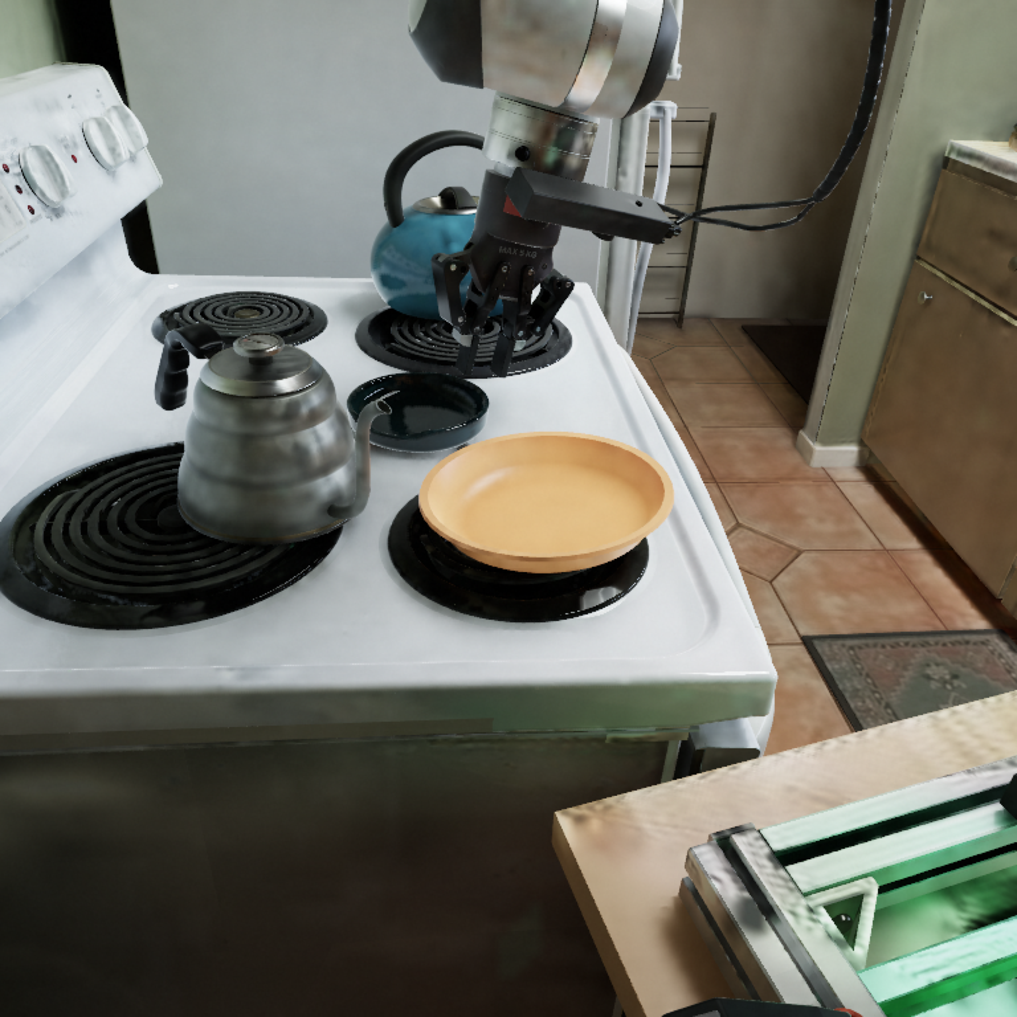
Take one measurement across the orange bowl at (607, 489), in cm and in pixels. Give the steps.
True size ≈ 17.7 cm
Opposite edges: (418, 502), (674, 502)
Size in pixels = 674 - 418 = 256 px
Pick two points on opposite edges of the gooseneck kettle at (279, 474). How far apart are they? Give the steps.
True size ≈ 10.7 cm
Opposite edges: (267, 545), (293, 393)
Size in pixels = √((293 - 267)² + (545 - 393)²) = 154 px
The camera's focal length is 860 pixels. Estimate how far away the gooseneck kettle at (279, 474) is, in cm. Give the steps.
Distance from the camera = focal length × true size / size in pixels = 860 × 10.7 / 154 = 59.8 cm
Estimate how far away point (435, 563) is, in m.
0.642
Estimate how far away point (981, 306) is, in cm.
200.9
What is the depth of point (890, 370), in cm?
240.6
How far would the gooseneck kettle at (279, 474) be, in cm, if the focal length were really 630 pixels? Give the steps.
Distance from the camera = focal length × true size / size in pixels = 630 × 10.7 / 154 = 43.8 cm
